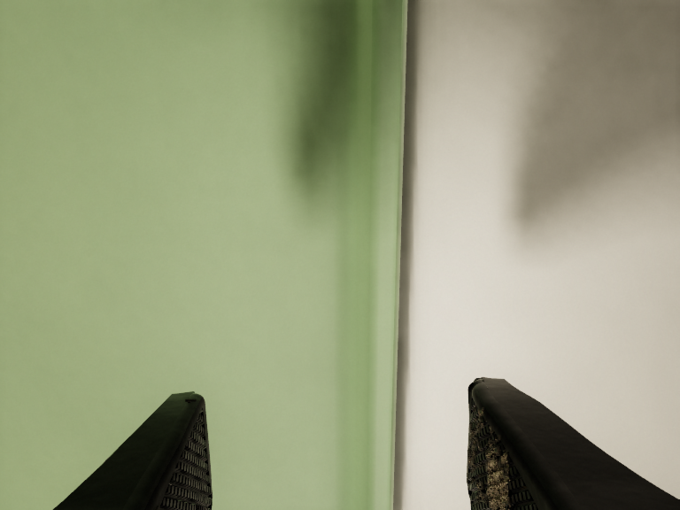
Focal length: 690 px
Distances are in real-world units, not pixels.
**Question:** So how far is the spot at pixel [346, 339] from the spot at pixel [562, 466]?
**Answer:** roughly 8.5cm

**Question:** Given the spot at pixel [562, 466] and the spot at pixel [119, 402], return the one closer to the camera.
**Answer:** the spot at pixel [562, 466]

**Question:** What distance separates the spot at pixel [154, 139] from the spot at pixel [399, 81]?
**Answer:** roughly 6.2cm

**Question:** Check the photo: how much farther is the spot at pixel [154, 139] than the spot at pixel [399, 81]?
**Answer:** roughly 3.0cm

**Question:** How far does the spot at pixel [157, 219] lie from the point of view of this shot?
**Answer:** roughly 16.6cm

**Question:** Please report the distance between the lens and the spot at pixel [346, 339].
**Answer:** roughly 16.6cm

